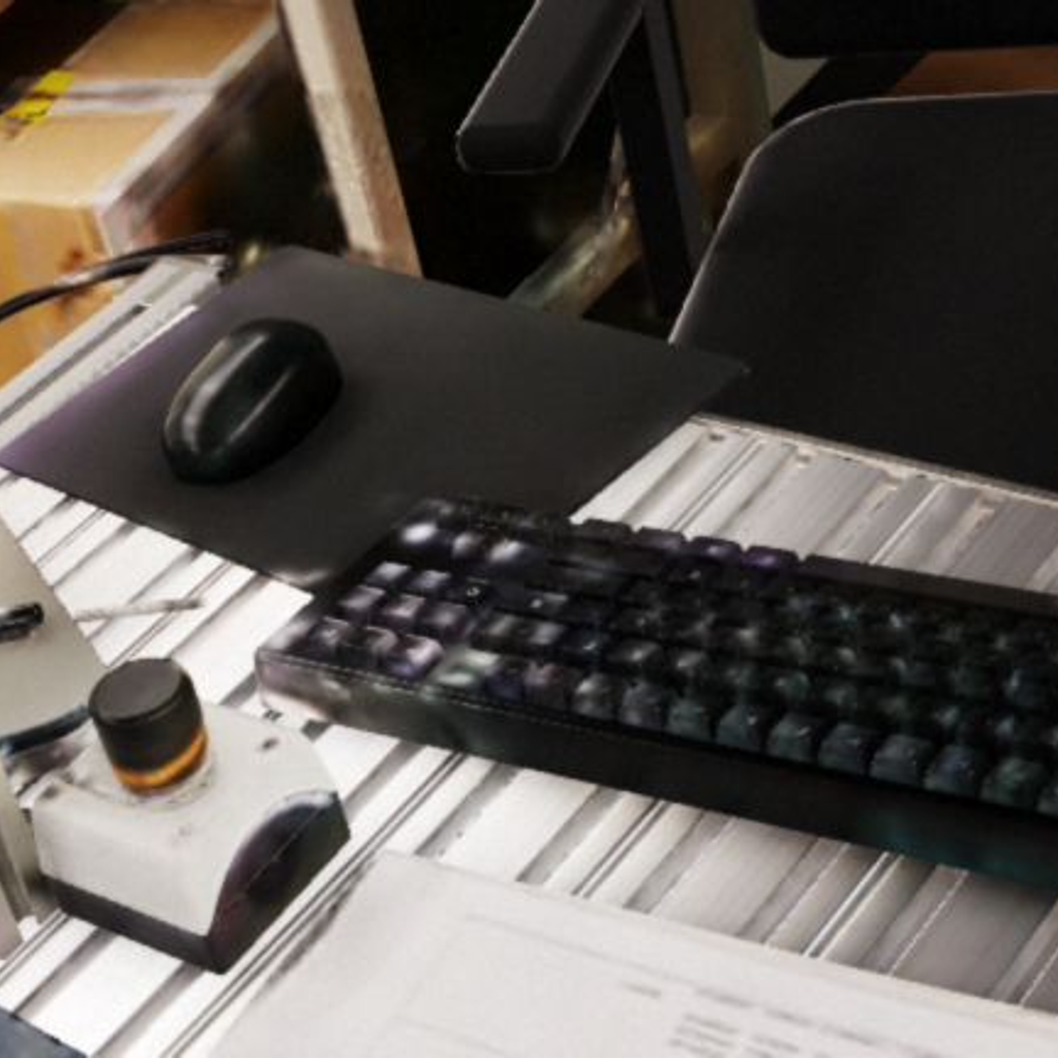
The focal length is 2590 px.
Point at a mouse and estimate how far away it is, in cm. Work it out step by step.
Location: (260, 405)
Edge pixels: (173, 477), (320, 330)
Apparent size = sqrt((320 - 173)^2 + (477 - 330)^2) = 208 px
True size ≈ 9.1 cm
Distance = focal length * true size / apparent size = 2590 * 9.1 / 208 = 113.3 cm
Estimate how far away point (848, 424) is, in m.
1.428
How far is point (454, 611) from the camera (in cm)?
93.5
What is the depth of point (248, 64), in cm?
228.8
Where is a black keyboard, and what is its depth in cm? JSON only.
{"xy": [1049, 794], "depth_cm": 78.3}
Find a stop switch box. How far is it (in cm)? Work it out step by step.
Location: (236, 829)
Edge pixels: (71, 761), (308, 885)
Apparent size = sqrt((308 - 71)^2 + (885 - 761)^2) = 267 px
True size ≈ 9.1 cm
Distance = focal length * true size / apparent size = 2590 * 9.1 / 267 = 88.3 cm
